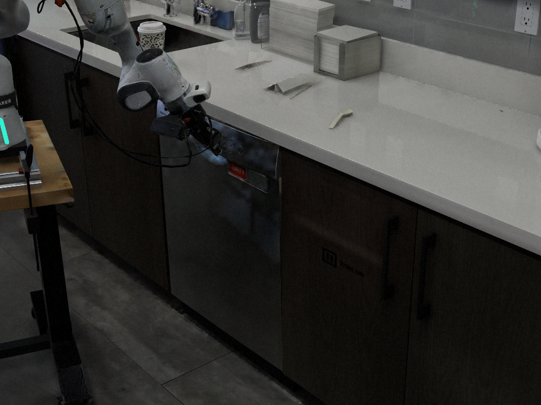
> I'd like the distance from the camera to pixel <452, 330>.
a. 4.2 meters
b. 20.2 meters
c. 9.2 meters
d. 1.9 meters
d
> how far apart the metal napkin dispenser at pixel <358, 61> and the white plastic cup lid at pixel <145, 28>
a. 0.7 meters
b. 1.1 meters
c. 0.4 meters
d. 0.2 meters
a
> Tell me the distance from the viewpoint to the white plastic cup lid at pixel <145, 28>.
a. 4.5 meters
b. 2.7 meters
b
> what is distance of pixel <466, 297> to the camera
a. 3.1 meters
b. 1.8 meters
b
> Distance from camera to the metal napkin dispenser at pixel <358, 61>: does it exceed 1 meter?
a. Yes
b. No
a
> How much further from the lens than pixel <46, 195> is the clear towel holder at pixel <285, 36>?
a. 1.3 meters
b. 0.6 meters
c. 0.9 meters
b
> Compute the depth of pixel <328, 203> in camera coordinates.
a. 1.0 meters
b. 2.1 meters
b
